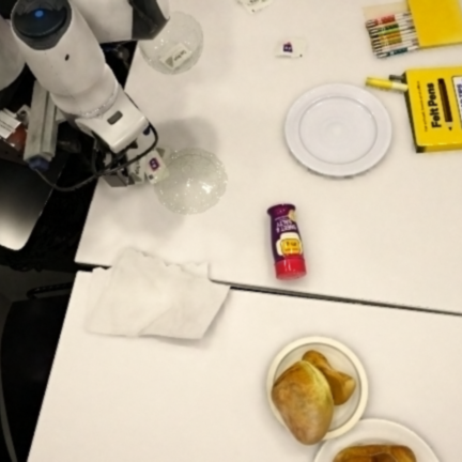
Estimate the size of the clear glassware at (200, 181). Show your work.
True span ≈ 12.6 cm
Opposite edges: (154, 181), (226, 181)
Span in pixels = 226 - 154 = 72 px
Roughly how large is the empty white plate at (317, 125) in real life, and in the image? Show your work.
True span ≈ 18.9 cm
Opposite edges: (284, 129), (392, 129)
Span in pixels = 392 - 284 = 108 px
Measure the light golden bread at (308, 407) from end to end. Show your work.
True span ≈ 10.1 cm
Opposite edges: (286, 369), (325, 435)
Span in pixels = √((325 - 286)² + (435 - 369)²) = 77 px
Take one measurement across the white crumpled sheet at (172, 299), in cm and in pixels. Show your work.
True span ≈ 22.1 cm
Opposite edges: (91, 285), (219, 308)
Span in pixels = √((219 - 91)² + (308 - 285)²) = 130 px
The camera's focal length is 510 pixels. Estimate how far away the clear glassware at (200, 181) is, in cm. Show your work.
Depth = focal length · true span / span in pixels = 510 · 12.6 / 72 = 89.2 cm
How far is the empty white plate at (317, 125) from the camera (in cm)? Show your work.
Depth = focal length · true span / span in pixels = 510 · 18.9 / 108 = 89.2 cm
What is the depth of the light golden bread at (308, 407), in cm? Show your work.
Depth = focal length · true span / span in pixels = 510 · 10.1 / 77 = 66.9 cm
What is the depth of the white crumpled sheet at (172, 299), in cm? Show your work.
Depth = focal length · true span / span in pixels = 510 · 22.1 / 130 = 86.7 cm
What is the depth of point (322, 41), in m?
0.988
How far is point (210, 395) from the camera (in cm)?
76.7
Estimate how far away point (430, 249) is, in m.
0.827
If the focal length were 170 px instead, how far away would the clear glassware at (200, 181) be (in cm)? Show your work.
Depth = focal length · true span / span in pixels = 170 · 12.6 / 72 = 29.8 cm
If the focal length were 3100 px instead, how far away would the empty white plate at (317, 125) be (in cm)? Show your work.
Depth = focal length · true span / span in pixels = 3100 · 18.9 / 108 = 542.5 cm
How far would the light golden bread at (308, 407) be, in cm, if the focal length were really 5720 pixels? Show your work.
Depth = focal length · true span / span in pixels = 5720 · 10.1 / 77 = 750.3 cm
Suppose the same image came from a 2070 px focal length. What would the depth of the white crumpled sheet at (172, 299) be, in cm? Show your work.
Depth = focal length · true span / span in pixels = 2070 · 22.1 / 130 = 351.9 cm
